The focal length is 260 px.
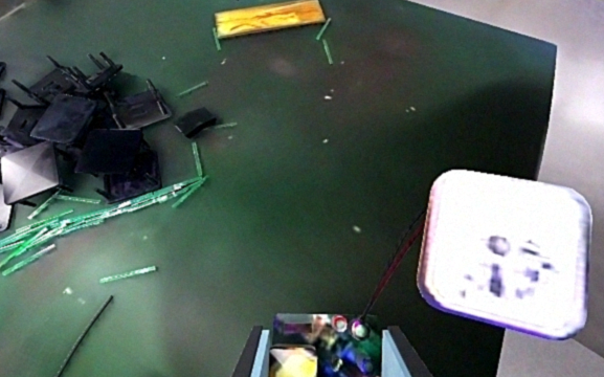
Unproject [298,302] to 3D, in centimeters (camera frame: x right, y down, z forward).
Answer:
(-0.2, 7.9, 17.9)

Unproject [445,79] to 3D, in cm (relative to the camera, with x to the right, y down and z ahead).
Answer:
(14.6, -11.1, 26.2)

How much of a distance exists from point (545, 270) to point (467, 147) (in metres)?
0.192

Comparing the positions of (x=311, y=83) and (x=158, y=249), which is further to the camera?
(x=311, y=83)

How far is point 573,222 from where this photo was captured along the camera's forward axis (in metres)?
0.067

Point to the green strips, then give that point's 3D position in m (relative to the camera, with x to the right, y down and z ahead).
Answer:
(27, 247), at (-0.201, 0.044, 0.193)

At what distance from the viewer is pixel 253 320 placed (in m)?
0.175

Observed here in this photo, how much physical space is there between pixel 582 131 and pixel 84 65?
65.06 inches

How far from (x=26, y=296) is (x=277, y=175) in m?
0.196

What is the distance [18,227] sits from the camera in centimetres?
20.4

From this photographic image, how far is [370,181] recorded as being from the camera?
216mm

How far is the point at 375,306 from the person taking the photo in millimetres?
178

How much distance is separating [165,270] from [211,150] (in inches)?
4.10

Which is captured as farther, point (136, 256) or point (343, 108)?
point (343, 108)

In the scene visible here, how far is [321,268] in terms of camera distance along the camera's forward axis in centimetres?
18.8

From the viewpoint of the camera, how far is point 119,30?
11.67 inches

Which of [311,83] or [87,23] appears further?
[87,23]

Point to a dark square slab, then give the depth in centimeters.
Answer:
(56, 128), 21.5 centimeters

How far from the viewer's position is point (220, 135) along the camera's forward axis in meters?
0.237
